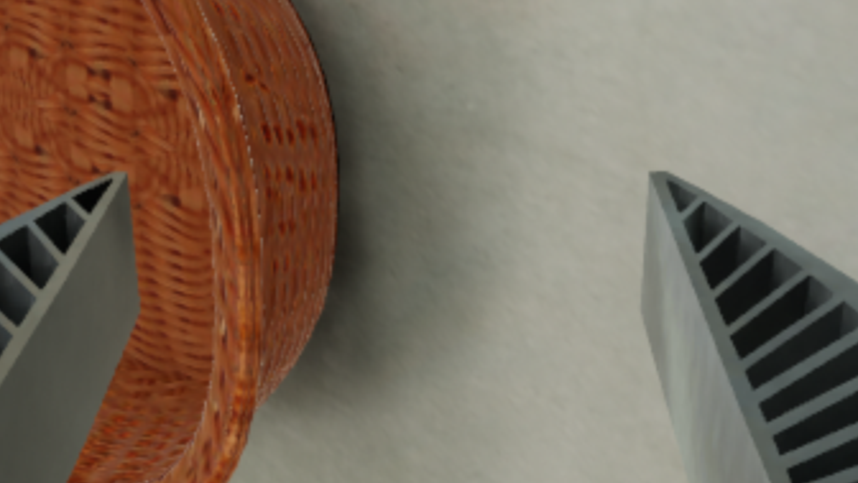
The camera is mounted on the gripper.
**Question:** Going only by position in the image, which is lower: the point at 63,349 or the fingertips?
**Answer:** The point at 63,349

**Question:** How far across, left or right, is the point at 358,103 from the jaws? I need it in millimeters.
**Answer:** Left 16 millimeters

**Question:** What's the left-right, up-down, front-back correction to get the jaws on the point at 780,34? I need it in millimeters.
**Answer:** Right 84 millimeters, up 15 millimeters, forward 74 millimeters

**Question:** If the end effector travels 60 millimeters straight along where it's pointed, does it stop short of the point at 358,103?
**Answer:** Yes

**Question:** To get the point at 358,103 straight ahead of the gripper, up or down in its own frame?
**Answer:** Down

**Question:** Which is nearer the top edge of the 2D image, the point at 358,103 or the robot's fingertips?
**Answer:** The point at 358,103

